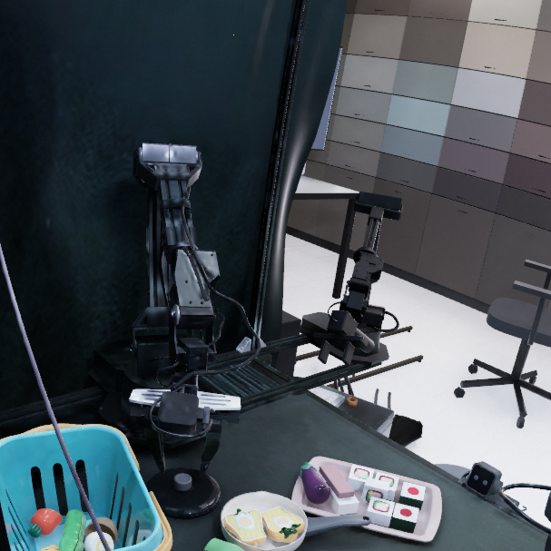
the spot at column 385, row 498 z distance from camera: 826 mm.
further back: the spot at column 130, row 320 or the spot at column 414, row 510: The spot at column 130, row 320.
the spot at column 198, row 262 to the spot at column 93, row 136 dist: 341 mm.
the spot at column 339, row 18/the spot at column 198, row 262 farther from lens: The spot at column 339, row 18.
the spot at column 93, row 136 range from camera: 961 mm.
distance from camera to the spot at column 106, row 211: 1084 mm.
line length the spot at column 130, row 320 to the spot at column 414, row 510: 655 mm.
